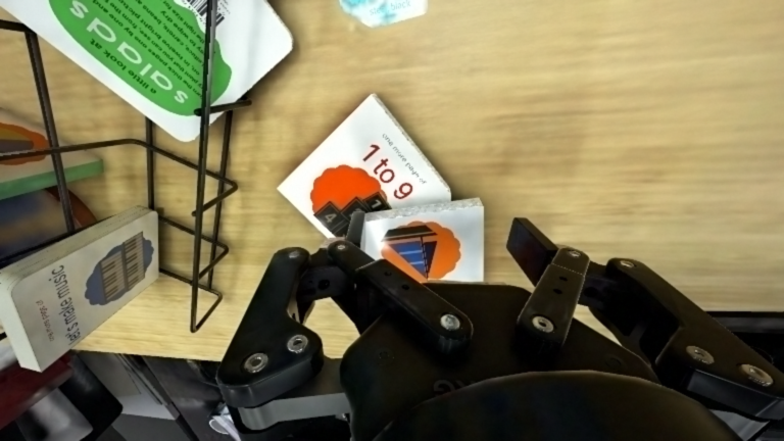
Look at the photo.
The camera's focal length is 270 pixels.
Question: Determine the axial distance between the fingertips and point (721, 201). Round it.
Answer: About 0.01 m along the axis.

Question: Determine the axial distance between the fingertips and point (756, 79). Round it.
Answer: About 0.01 m along the axis.

Question: Determine the axial distance between the fingertips and point (295, 439). Round it.
Answer: About 0.06 m along the axis.

Question: Sideways and up-down adjustment to point the claw at the white book at (384, 152)? Round it.
Answer: Translate 0.03 m to the left and 0.04 m up.

